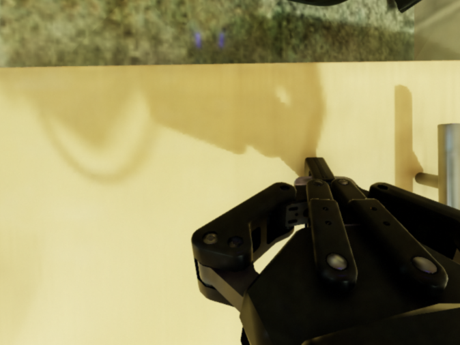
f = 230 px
Ignoring sideways offset, point column 356, row 121 is ahead of the fingertips along the tool axis by 1.6 centimeters.
Ignoring sideways offset, point column 352, row 80 is ahead of the fingertips along the tool axis by 2.6 centimeters.
Laterally, point column 352, row 80 lies away from the gripper tips by 2.9 centimeters right.
Per the wrist feed, pointing the jaws at point column 352, row 80 needs a move up.
To line the gripper up with point column 356, row 121, it needs to move 3.3 centimeters right.
In end-effector coordinates, the vertical delta from the gripper's pointing axis to point column 356, row 121 is 3.3 centimeters up.
